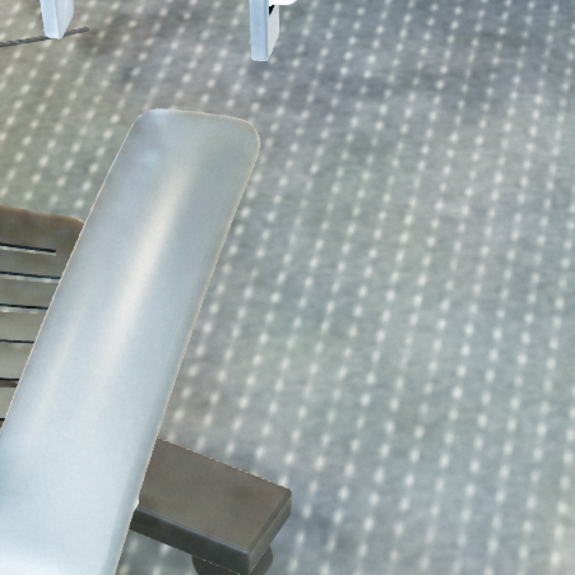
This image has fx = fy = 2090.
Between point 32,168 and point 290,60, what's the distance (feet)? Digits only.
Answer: 1.0
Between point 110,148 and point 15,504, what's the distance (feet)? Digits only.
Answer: 3.9
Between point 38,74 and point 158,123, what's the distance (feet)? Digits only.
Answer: 3.7
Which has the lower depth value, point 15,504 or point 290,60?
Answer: point 15,504
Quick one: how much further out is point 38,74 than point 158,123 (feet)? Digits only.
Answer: 3.7
